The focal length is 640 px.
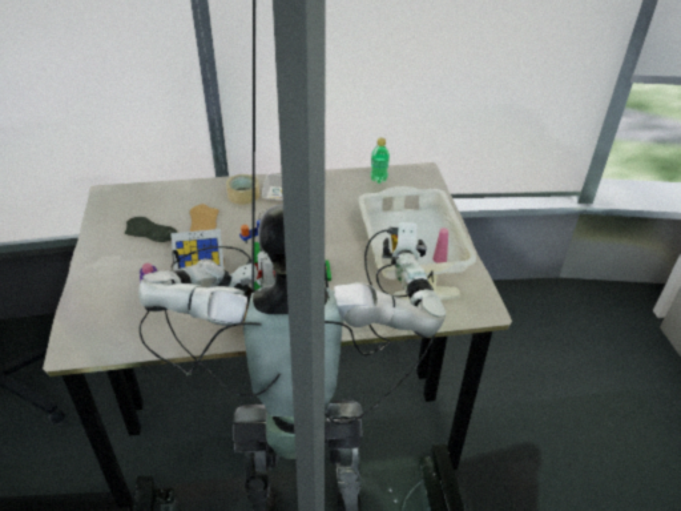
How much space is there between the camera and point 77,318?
1682 millimetres

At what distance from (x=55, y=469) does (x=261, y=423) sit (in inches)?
42.57

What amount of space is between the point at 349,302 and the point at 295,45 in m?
0.75

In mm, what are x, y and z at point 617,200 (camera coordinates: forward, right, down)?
(2710, 1182, -235)

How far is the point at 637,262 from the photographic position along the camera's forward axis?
2.90m

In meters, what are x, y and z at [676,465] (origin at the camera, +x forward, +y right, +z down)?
(2.254, 1.190, 0.742)

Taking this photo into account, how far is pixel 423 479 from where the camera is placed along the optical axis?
211.4 cm

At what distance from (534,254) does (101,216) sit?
6.087ft

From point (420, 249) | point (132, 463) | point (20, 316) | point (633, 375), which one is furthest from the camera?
point (20, 316)

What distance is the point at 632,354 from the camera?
2.64 meters

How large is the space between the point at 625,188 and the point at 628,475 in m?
1.23

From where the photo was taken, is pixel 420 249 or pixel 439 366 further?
pixel 439 366

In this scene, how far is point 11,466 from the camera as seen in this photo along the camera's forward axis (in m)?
2.20

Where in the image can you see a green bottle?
(377, 161)

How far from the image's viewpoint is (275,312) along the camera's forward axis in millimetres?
1273

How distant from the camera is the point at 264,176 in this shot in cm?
220.6

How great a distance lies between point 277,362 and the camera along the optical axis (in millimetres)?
1334

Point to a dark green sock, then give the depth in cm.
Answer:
(161, 233), 194.5 cm

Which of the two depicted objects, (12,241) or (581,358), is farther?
(581,358)

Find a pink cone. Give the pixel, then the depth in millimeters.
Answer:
(443, 250), 1771 millimeters
